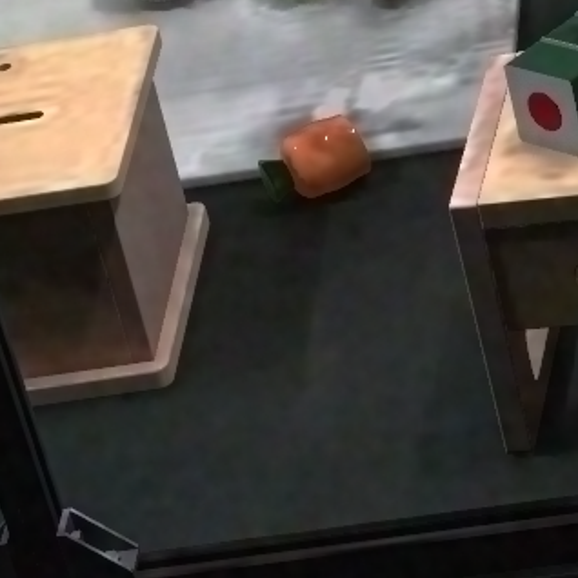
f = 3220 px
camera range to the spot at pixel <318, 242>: 5.1 ft
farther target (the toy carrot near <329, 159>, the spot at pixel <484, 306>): The toy carrot near <329, 159>
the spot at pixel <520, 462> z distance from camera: 4.4 ft
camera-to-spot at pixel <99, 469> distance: 4.7 ft
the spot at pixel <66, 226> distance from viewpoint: 4.7 ft
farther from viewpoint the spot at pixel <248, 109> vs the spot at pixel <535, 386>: The spot at pixel <248, 109>
